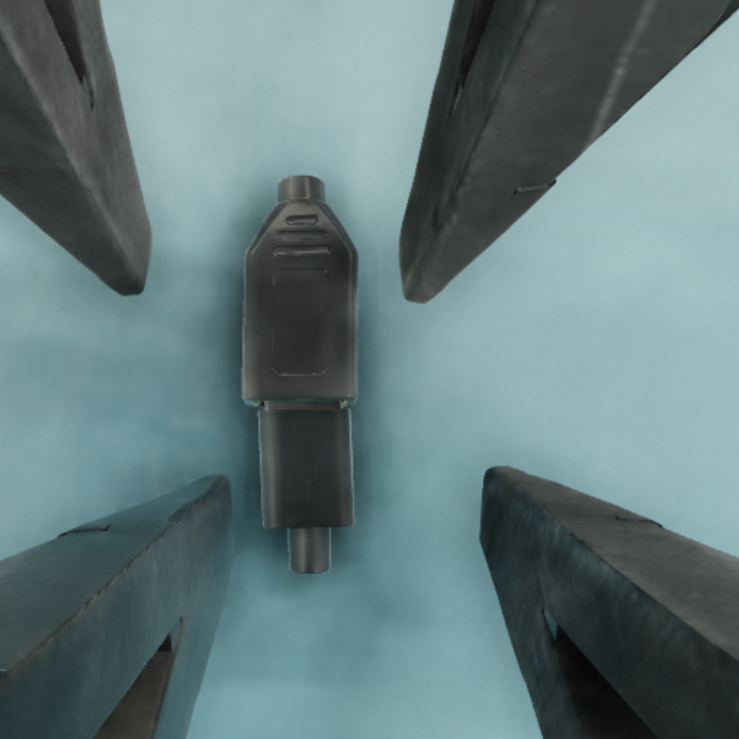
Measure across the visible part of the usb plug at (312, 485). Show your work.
Actual span ≈ 1.4 cm
Endpoints: (261, 488), (352, 484)
Span in the image = sqrt((352 - 261)^2 + (488 - 484)^2) = 91 px
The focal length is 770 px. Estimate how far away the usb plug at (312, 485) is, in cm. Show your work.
Distance = focal length * actual span / span in the image = 770 * 1.4 / 91 = 11.8 cm
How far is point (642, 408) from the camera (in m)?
0.126
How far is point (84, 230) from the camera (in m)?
0.092
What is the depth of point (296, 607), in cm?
12.3
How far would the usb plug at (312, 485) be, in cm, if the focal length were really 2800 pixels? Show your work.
Distance = focal length * actual span / span in the image = 2800 * 1.4 / 91 = 43.1 cm
